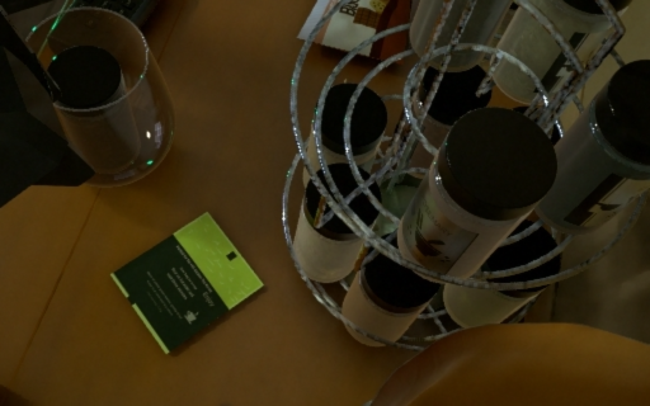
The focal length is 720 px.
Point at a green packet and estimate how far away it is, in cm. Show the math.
Location: (169, 293)
Opposite edges: (138, 314), (234, 246)
Size in pixels = sqrt((234 - 138)**2 + (314 - 246)**2) = 118 px
Physical size ~ 7.5 cm
Depth = focal length * physical size / size in pixels = 720 * 7.5 / 118 = 45.8 cm
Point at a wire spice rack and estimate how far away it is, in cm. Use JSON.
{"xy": [397, 182], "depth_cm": 50.1}
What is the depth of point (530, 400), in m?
0.26
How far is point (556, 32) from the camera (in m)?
0.26
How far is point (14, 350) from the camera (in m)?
0.44
